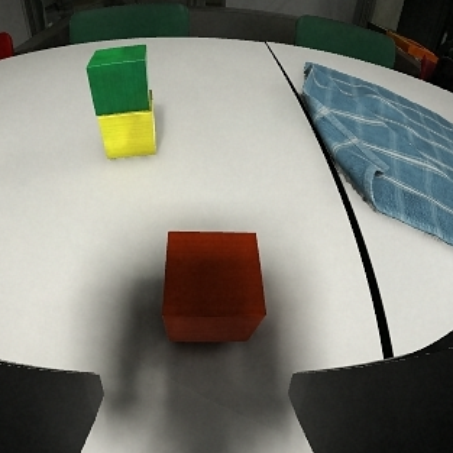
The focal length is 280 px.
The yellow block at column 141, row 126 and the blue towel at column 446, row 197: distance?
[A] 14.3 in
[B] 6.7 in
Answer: [A]
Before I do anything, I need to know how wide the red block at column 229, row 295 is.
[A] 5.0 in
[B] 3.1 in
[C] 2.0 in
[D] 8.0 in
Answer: [C]
